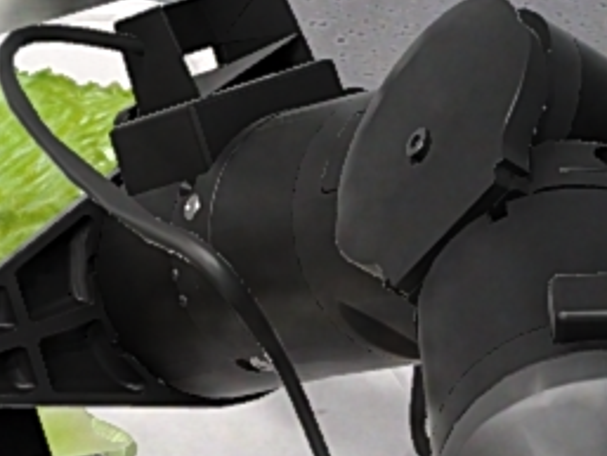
Point (586, 3) sits 125.0 centimetres from the camera.
Seen from the camera, point (192, 419) lies at a depth of 109.5 centimetres.
Straight-line distance, point (88, 64) to point (570, 98): 41.1 centimetres.
Of the two, point (88, 64) and point (157, 253), the farther is point (88, 64).
The direct distance between point (192, 419) and point (466, 216) works out to 30.5 centimetres.
The distance from the camera to point (570, 98) is 81.4 centimetres.
